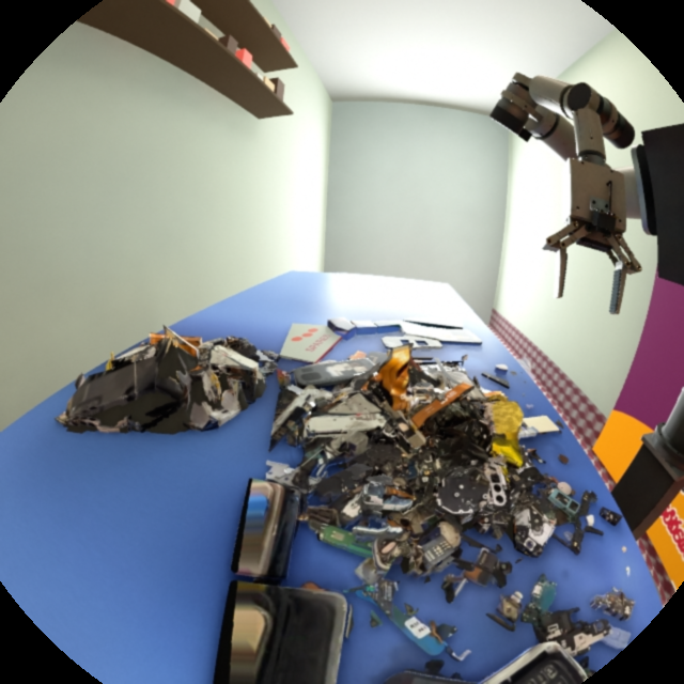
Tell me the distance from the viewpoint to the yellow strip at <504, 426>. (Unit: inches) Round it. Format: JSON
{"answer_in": 10}
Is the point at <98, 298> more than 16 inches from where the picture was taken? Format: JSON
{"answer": true}
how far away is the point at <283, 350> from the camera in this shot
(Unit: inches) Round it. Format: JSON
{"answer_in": 18}
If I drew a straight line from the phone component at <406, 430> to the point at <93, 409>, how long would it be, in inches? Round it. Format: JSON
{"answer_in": 13}
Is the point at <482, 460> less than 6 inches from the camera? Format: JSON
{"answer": false}
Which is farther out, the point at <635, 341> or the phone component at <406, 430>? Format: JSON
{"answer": "point at <635, 341>"}
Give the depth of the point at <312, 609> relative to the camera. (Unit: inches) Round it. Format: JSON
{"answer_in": 4}
